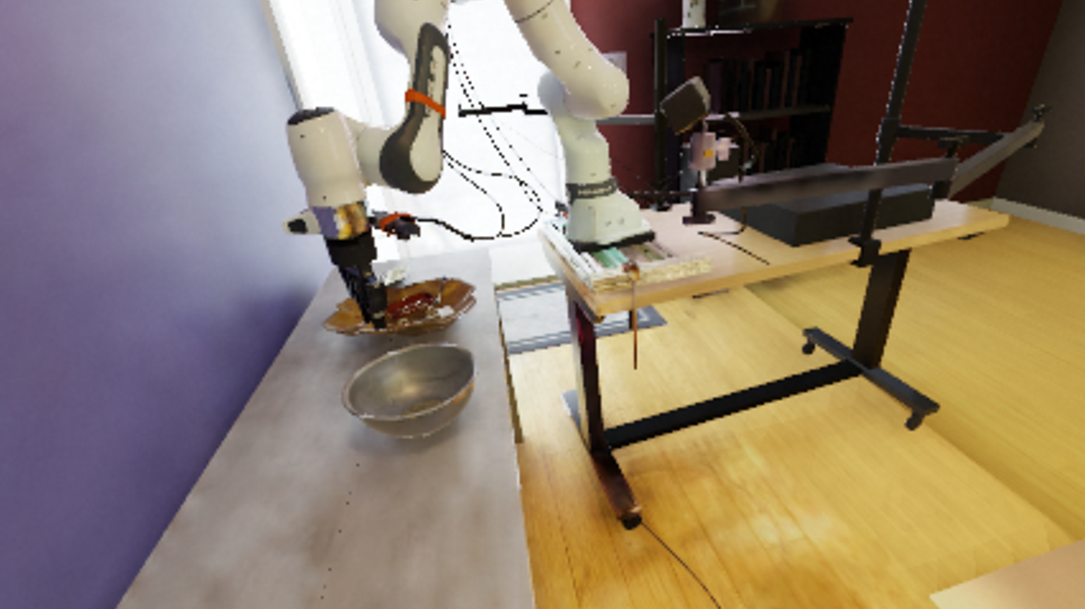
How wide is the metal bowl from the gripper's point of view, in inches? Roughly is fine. 8
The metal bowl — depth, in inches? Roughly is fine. 32
